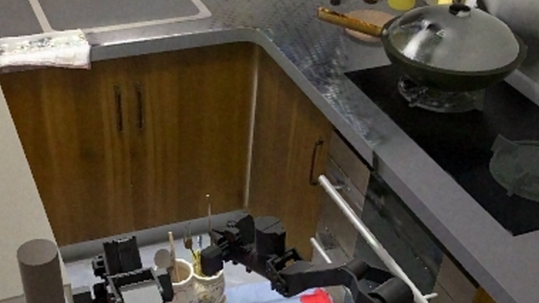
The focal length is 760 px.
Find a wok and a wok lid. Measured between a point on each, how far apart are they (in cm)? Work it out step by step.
Wok: at (411, 66), depth ~ 183.3 cm
Wok lid: at (494, 47), depth ~ 181.5 cm
Difference across the image ~ 19.5 cm
Depth difference = 183.3 - 181.5 = 1.8 cm
Straight-line distance = sqrt(difference across the image**2 + depth difference**2) = sqrt(19.5**2 + 1.8**2) = 19.6 cm
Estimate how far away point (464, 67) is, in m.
1.799
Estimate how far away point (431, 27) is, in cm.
184.5
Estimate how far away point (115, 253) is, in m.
1.252
